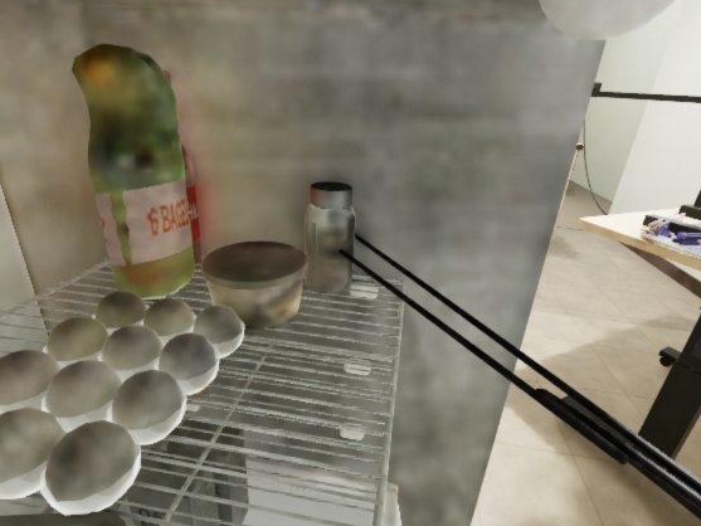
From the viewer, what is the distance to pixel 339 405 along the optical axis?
0.322m

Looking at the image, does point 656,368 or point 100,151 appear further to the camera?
point 656,368

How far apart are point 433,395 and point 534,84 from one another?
47.8 cm

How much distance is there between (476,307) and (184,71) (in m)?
0.510

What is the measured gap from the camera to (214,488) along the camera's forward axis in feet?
1.846

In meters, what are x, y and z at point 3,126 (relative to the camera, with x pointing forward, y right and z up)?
(0.418, -0.378, 0.149)

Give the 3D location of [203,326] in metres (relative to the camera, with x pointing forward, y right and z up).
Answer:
(0.351, -0.135, -0.058)

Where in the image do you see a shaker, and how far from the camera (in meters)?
[329,268], 0.478 meters

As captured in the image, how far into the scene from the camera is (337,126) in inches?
18.78

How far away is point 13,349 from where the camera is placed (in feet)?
1.528

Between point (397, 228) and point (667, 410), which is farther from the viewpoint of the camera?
point (667, 410)

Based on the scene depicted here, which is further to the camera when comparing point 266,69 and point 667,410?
point 667,410

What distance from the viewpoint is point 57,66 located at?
46.6 centimetres

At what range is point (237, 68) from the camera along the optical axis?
470 millimetres

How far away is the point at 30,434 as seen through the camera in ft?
0.764

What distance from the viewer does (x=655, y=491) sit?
1.137m

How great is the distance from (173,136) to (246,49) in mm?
148

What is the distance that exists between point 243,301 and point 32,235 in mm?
295
